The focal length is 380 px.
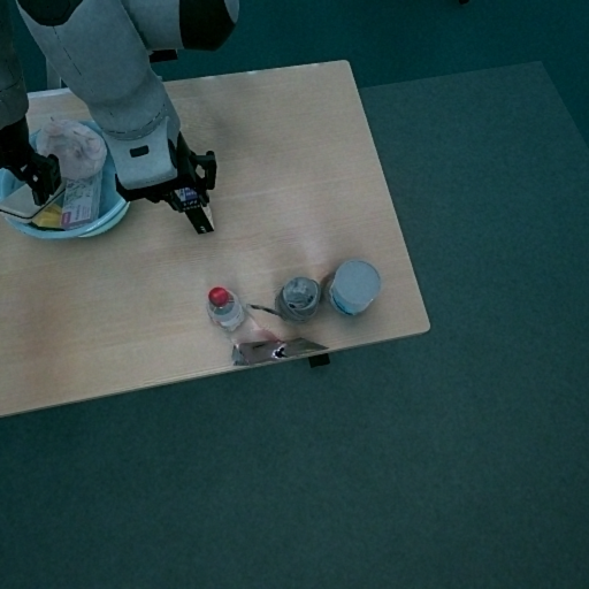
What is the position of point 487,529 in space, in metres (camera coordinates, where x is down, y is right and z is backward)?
(0.767, 0.628, -1.235)

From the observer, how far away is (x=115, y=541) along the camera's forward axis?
118.4 centimetres

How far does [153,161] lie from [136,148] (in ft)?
0.077

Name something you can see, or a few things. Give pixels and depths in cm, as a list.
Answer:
- bath puff [66,139]: 61.7 cm
- clear bottle [222,315]: 56.1 cm

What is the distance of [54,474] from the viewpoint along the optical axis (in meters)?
1.234

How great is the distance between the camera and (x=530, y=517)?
125.1 cm

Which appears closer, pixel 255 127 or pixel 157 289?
pixel 157 289

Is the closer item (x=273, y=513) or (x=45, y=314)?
(x=45, y=314)

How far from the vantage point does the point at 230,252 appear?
0.692m

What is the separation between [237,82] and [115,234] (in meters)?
0.418

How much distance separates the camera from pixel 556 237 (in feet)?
5.156

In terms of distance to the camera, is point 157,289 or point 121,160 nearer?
point 121,160

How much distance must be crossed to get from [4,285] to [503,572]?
1567mm

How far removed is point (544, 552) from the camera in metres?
1.221

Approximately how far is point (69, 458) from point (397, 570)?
111.6 cm

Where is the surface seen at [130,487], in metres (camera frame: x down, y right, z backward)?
(0.626, -0.533, -1.231)

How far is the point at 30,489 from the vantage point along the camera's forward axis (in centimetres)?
121.8

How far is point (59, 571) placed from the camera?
45.47 inches
